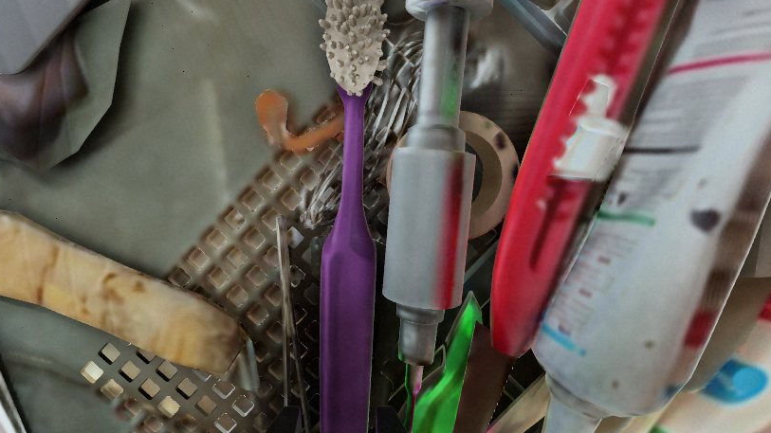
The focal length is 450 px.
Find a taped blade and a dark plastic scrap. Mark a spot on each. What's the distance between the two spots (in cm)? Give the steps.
Taped blade: at (1, 261), depth ≈ 12.3 cm
Dark plastic scrap: at (77, 88), depth ≈ 11.9 cm
Offset in the image plane ≈ 5.1 cm
Depth offset = 12.3 - 11.9 = 0.4 cm
Distance = sqrt(offset in the image plane^2 + depth offset^2) = sqrt(5.1^2 + 0.4^2) = 5.1 cm
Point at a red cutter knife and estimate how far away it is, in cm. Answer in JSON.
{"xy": [607, 42], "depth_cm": 9.6}
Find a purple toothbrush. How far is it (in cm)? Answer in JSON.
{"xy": [350, 304], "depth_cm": 11.6}
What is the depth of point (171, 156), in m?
0.12
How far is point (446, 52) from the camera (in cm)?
9.3
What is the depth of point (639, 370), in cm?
8.9
